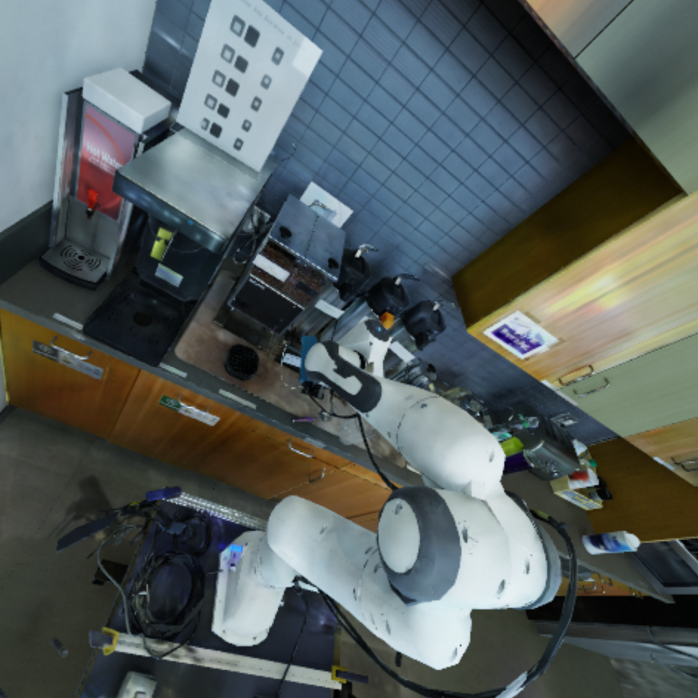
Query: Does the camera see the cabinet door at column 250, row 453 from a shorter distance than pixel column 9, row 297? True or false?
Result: false
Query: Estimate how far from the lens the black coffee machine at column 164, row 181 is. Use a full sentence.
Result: In camera coordinates, the black coffee machine at column 164, row 181 has a depth of 55.6 centimeters.
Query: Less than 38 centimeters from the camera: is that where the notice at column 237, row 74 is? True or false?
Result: false
